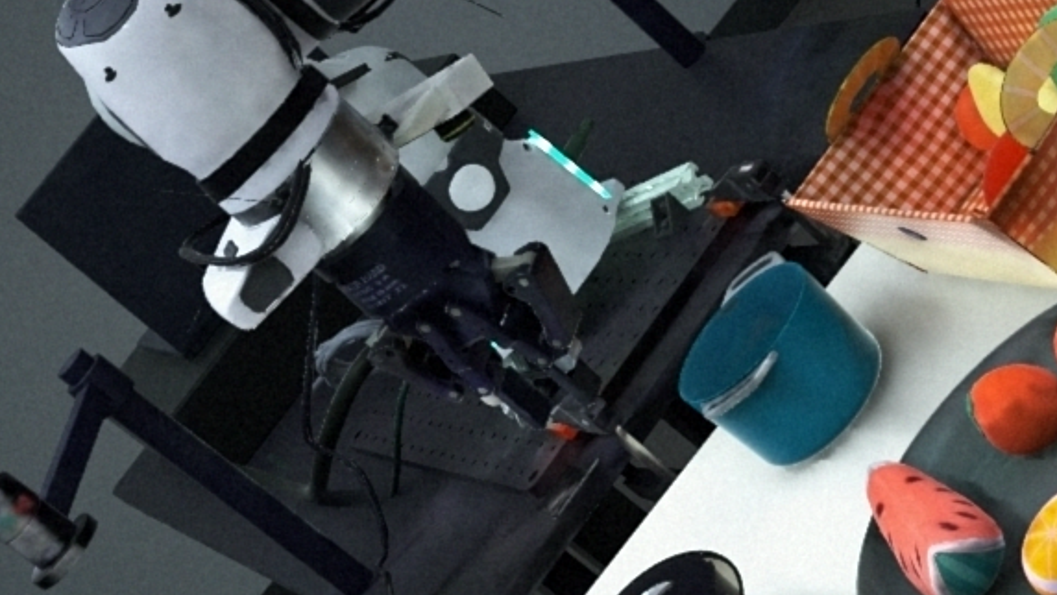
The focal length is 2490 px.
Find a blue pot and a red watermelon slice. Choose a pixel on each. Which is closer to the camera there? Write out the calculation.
Blue pot: pixel (786, 398), depth ~ 155.2 cm
Red watermelon slice: pixel (948, 547), depth ~ 125.7 cm
Depths: 125.7 < 155.2
Answer: red watermelon slice
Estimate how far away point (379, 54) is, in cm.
183.6
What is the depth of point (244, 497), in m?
1.90
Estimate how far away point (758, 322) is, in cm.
164.9
